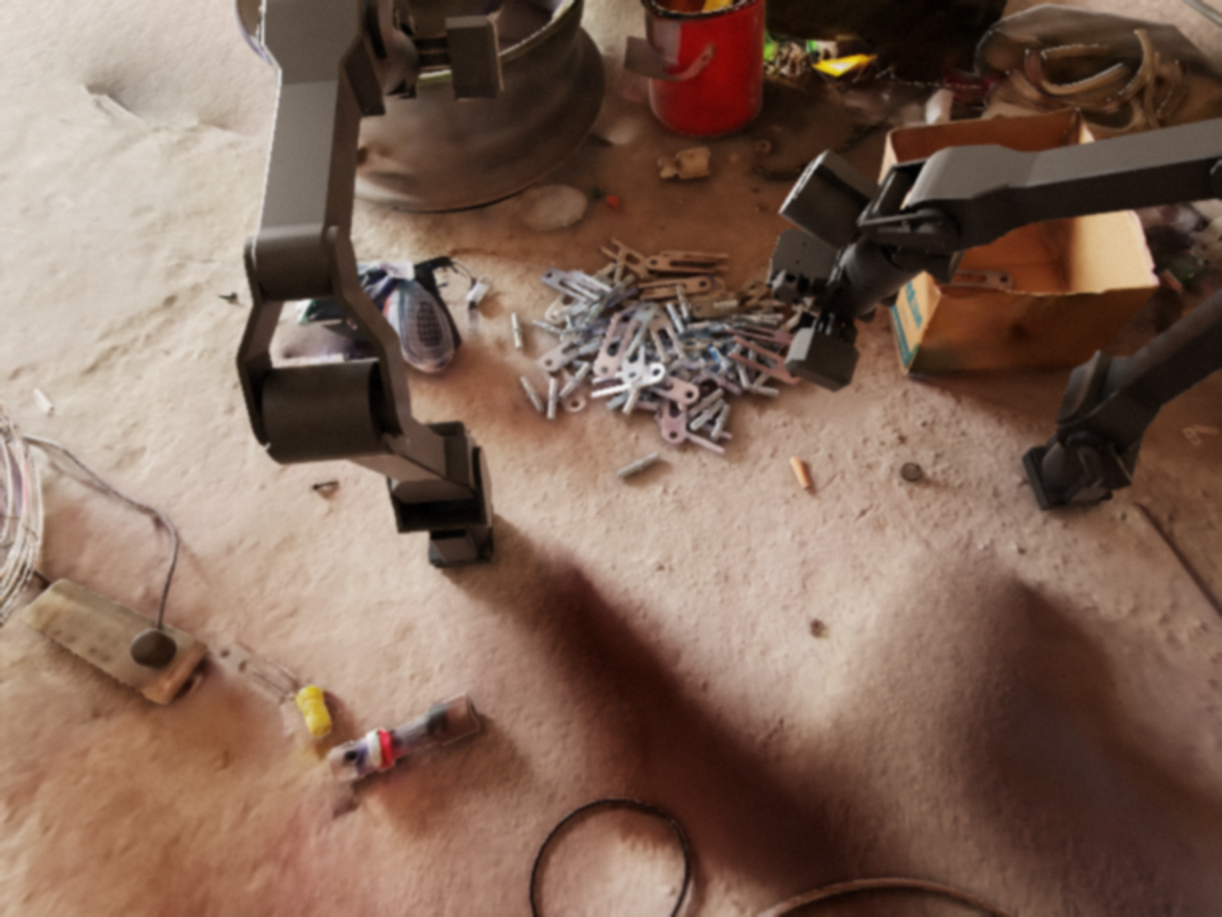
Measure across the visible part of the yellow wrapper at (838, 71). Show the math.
True size ≈ 6.8 cm
Endpoints: (820, 74), (871, 66)
Apparent size = sqrt((871 - 820)^2 + (74 - 66)^2) = 52 px
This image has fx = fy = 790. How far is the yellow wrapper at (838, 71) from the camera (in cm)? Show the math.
Distance from the camera = focal length * true size / apparent size = 790 * 6.8 / 52 = 103.3 cm
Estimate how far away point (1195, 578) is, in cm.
77.2
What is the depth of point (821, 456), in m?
0.854
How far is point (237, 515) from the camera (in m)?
0.852
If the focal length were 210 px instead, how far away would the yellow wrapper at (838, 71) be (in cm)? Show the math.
Distance from the camera = focal length * true size / apparent size = 210 * 6.8 / 52 = 27.5 cm
